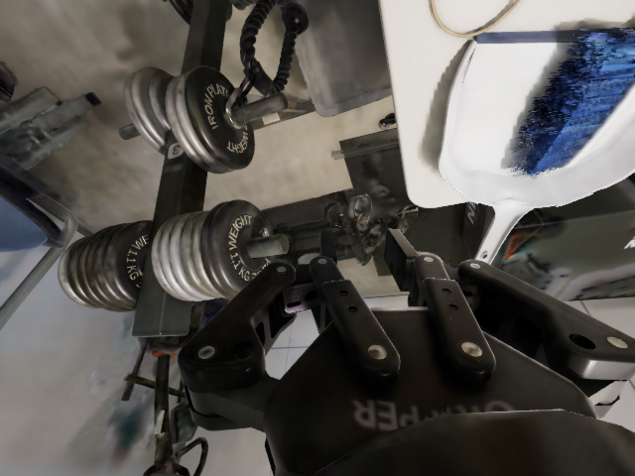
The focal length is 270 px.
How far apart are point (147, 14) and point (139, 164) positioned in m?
0.79

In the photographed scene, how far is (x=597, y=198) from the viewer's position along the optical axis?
97.0 centimetres

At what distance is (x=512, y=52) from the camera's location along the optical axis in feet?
0.97

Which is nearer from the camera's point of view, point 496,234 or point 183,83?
point 183,83

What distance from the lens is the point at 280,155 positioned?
4.708 ft

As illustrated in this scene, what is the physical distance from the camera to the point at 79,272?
363mm

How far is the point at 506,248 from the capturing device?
1.09 meters

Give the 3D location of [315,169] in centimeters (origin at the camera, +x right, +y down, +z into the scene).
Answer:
(-1.4, -37.9, 148.2)

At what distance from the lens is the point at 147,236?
0.40 metres

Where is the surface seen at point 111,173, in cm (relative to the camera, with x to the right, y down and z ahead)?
(-124.9, -39.4, 163.5)

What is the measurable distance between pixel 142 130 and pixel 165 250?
0.27 m

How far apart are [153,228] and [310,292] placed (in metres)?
0.37

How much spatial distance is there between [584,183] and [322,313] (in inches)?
18.63

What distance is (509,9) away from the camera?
0.27 meters

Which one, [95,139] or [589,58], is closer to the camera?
[589,58]

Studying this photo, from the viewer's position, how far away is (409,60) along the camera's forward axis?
0.32 m

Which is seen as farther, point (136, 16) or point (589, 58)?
point (136, 16)
